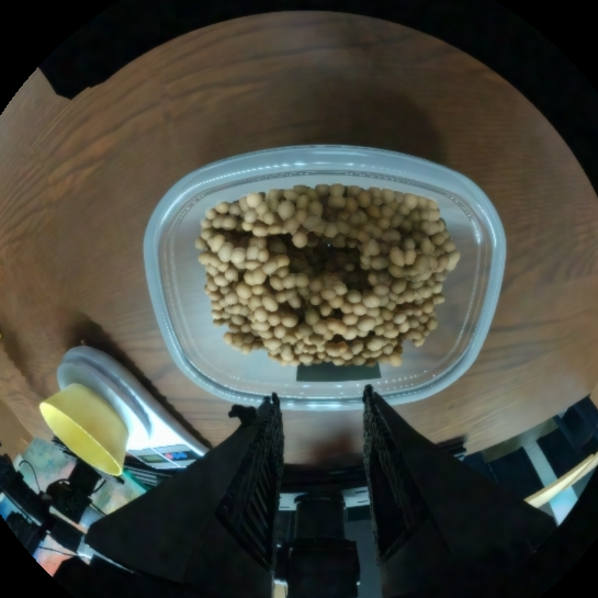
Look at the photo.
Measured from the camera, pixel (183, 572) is 0.6 inches away.
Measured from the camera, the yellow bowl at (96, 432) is 6.2 inches away.
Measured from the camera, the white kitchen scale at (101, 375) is 7.4 inches away.
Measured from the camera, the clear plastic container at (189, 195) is 3.3 inches away.
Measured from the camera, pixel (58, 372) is 7.5 inches away.
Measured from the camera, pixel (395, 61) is 4.2 inches away.
